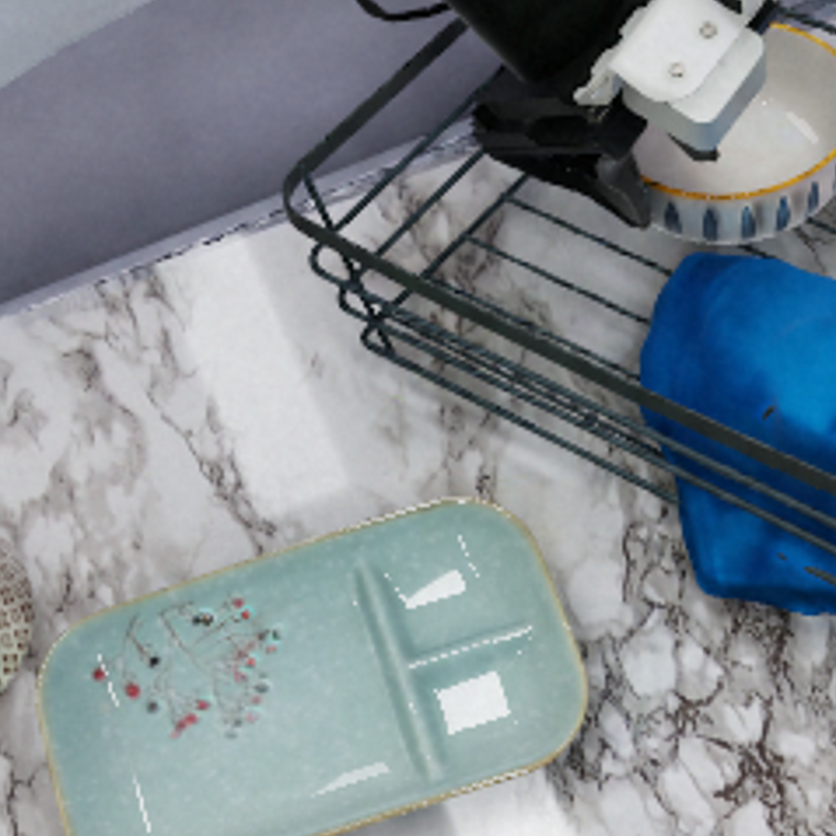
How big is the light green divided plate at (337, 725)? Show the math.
True span ≈ 22.1 cm
Edge pixels: (49, 777), (562, 609)
Span in pixels = √((562 − 49)² + (777 − 609)²) = 540 px
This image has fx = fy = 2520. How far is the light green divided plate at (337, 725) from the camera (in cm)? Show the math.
Distance from the camera = focal length × true span ÷ span in pixels = 2520 × 22.1 ÷ 540 = 103.1 cm
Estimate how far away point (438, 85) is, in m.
1.212
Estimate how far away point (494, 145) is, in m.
1.035
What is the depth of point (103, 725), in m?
1.053
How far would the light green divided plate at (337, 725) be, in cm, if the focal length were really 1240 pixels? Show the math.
Distance from the camera = focal length × true span ÷ span in pixels = 1240 × 22.1 ÷ 540 = 50.7 cm
